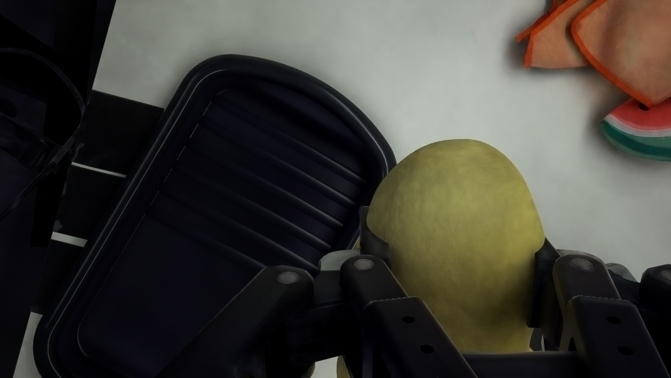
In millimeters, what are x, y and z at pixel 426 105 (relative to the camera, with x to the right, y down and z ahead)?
(65, -60, 381)

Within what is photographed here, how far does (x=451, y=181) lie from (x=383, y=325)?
0.174 feet

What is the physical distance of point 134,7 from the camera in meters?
0.36

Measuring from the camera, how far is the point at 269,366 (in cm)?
12.7

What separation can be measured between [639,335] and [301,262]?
0.28m

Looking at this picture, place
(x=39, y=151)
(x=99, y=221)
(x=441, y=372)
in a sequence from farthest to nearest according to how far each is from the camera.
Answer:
(x=39, y=151)
(x=99, y=221)
(x=441, y=372)

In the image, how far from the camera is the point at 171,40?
0.36 metres

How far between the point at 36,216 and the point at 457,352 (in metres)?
1.10

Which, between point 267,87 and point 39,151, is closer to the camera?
point 267,87

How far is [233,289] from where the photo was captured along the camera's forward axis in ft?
1.18

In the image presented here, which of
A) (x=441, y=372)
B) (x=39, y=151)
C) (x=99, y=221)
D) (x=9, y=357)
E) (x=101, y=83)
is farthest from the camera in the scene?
(x=9, y=357)

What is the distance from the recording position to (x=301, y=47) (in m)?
0.37

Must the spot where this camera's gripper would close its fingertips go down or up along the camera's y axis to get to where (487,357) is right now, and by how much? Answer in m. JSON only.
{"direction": "down", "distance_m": 0.018}

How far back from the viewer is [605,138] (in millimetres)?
397

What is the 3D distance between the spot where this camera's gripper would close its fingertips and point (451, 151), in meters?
0.04

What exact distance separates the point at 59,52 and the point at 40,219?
32.5 cm

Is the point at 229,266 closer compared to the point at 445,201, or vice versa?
the point at 445,201

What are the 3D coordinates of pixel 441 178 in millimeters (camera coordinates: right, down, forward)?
(28, -3, 139)

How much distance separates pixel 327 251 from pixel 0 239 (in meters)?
0.99

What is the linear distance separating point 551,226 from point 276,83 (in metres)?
0.23

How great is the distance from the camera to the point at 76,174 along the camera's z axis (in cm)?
35.2

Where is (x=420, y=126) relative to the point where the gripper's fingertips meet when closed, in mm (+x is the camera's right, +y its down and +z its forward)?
(28, -59, 206)

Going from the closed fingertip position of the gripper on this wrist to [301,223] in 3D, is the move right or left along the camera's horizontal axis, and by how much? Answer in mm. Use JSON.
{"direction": "left", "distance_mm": 57}

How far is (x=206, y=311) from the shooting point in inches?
14.11

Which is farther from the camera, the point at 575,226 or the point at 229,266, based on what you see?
the point at 575,226

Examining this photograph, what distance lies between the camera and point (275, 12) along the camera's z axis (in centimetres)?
36.9

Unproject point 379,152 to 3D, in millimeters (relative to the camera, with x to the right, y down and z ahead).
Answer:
(28, -24, 344)
